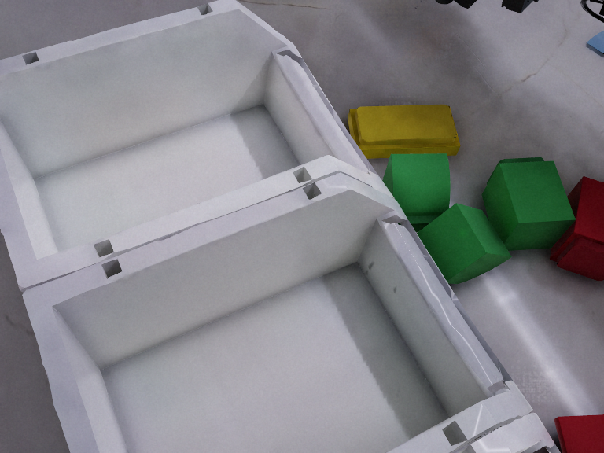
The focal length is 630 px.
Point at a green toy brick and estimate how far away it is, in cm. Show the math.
Location: (524, 218)
Edge pixels: (509, 159), (542, 248)
Span in pixels = √((542 - 509)² + (248 - 159)²) = 95 px
Actual span ≈ 5.4 cm
Distance = focal length × actual span / span in pixels = 630 × 5.4 / 95 = 35.8 cm
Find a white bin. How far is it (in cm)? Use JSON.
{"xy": [188, 104], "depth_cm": 36.7}
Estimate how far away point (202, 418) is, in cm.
29.8
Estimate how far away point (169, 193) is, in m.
0.359
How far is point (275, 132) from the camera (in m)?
0.386
